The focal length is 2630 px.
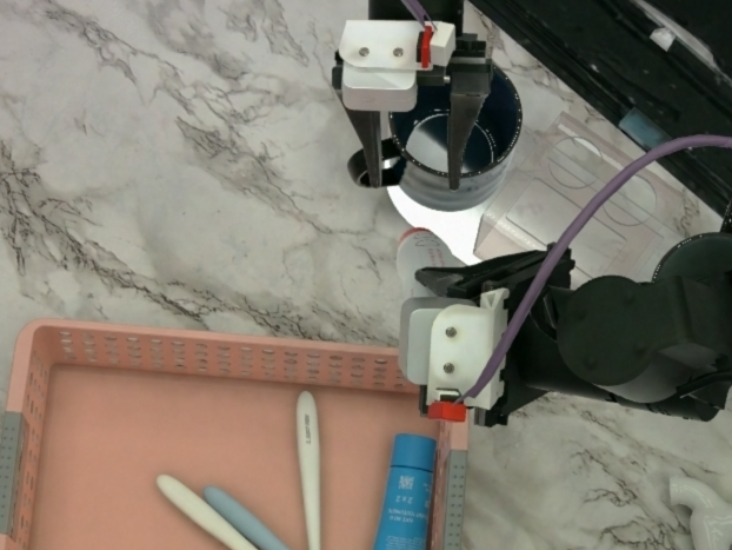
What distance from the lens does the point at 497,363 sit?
1.324m

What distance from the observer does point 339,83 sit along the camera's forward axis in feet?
5.013

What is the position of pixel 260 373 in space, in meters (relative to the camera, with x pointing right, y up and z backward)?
(-0.071, -0.066, -1.768)

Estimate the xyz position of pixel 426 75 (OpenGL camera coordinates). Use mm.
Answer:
(34, 111, -1471)

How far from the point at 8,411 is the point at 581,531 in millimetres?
392

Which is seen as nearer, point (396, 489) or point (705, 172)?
point (396, 489)

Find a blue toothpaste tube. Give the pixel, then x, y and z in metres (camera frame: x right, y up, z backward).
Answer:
[413,490], at (0.032, -0.143, -1.740)

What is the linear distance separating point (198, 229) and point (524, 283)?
17.66 inches

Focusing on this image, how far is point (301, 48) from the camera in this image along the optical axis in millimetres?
1867

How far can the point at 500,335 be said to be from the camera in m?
1.412

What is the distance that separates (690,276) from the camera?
1.804 m

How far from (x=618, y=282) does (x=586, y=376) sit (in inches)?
1.98

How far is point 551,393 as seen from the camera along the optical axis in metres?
1.796

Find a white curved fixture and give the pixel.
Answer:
[710, 529]

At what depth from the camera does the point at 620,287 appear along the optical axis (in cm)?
133.1

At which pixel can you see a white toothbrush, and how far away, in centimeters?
(312, 498), 175.7 centimeters

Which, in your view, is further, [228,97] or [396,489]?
[228,97]

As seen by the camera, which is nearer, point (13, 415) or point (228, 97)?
point (13, 415)

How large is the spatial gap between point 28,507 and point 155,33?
35.6 cm

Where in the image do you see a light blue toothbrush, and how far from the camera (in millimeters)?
[230, 512], 1751 millimeters

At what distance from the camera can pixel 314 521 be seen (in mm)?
1753
